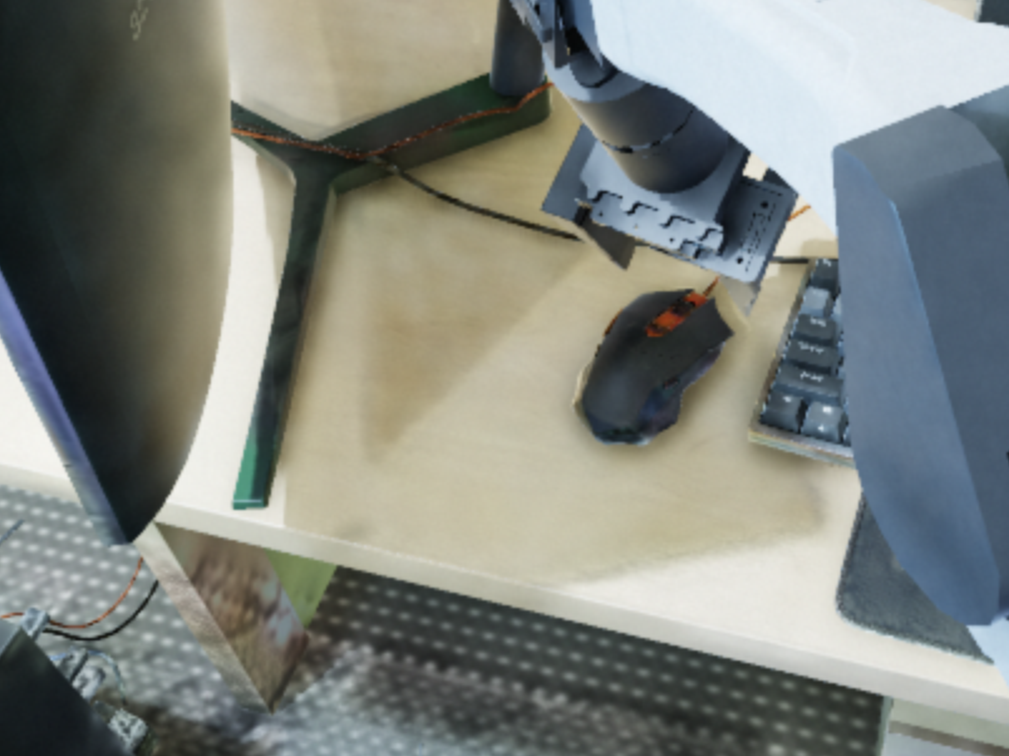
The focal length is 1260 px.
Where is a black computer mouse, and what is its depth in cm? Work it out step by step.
Position in the image: (691, 337)
Endpoints: (604, 334), (685, 389)
Size in pixels = √((685 - 604)² + (389 - 334)²) = 98 px
True size ≈ 6.0 cm
Depth = focal length × true size / size in pixels = 1260 × 6.0 / 98 = 77.1 cm
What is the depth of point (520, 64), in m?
0.91
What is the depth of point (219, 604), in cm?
130.3
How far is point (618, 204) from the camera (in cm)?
62.1
